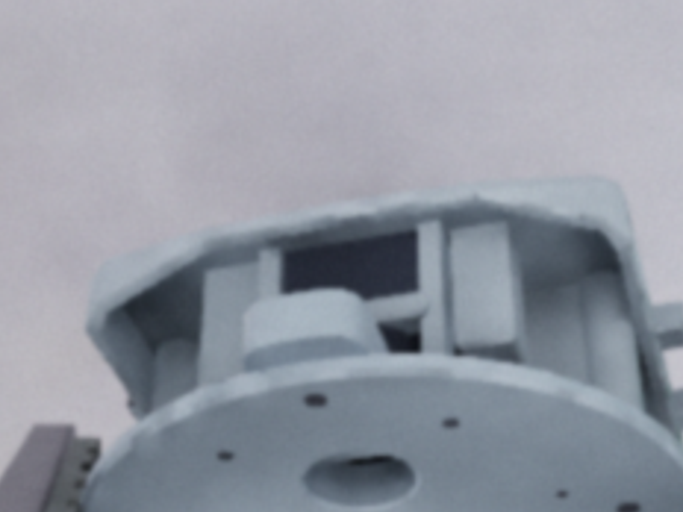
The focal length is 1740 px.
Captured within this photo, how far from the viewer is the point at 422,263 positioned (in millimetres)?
183

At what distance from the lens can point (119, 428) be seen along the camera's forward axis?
29.4 cm

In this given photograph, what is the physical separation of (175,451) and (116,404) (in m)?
0.12

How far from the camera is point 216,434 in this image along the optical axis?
0.547 feet

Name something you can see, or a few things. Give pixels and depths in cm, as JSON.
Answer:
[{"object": "white plastic housing", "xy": [425, 469], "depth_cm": 17.2}]

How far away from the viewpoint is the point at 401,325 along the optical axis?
7.08 inches

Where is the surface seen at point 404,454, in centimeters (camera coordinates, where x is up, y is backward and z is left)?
(-1.9, -17.0, -0.6)

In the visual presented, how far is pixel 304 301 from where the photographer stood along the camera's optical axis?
160 mm

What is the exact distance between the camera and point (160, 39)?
242 millimetres

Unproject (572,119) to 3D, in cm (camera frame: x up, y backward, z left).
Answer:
(2.0, -25.5, -3.4)

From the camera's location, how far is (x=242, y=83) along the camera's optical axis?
0.814 feet

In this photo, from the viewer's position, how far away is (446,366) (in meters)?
0.16
